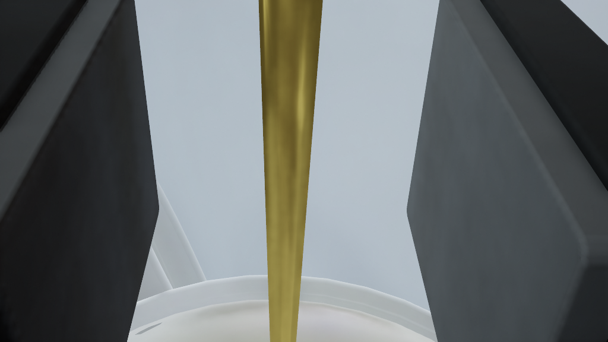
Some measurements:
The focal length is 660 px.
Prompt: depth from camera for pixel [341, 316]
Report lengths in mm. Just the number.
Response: 128

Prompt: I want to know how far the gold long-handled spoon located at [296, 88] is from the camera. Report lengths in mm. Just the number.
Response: 72

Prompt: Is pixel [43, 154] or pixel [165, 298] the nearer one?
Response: pixel [43, 154]

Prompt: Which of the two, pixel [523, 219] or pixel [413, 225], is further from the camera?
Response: pixel [413, 225]

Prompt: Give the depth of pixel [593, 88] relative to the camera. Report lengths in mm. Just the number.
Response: 44

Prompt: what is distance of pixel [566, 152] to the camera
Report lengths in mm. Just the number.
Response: 39

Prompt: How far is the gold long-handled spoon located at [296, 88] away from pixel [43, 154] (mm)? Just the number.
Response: 38

